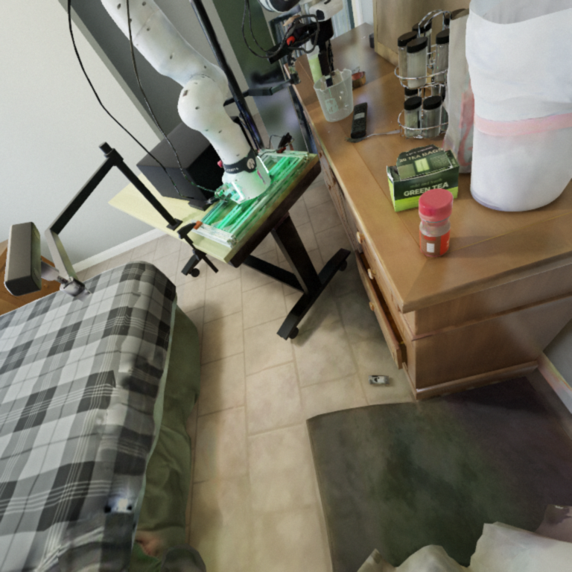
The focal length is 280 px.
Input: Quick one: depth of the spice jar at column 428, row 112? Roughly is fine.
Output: Approximately 0.72 m
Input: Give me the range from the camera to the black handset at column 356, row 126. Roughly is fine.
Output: Approximately 0.92 m
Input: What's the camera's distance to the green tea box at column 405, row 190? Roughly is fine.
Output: Approximately 0.63 m
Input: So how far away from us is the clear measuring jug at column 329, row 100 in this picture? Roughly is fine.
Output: Approximately 0.98 m
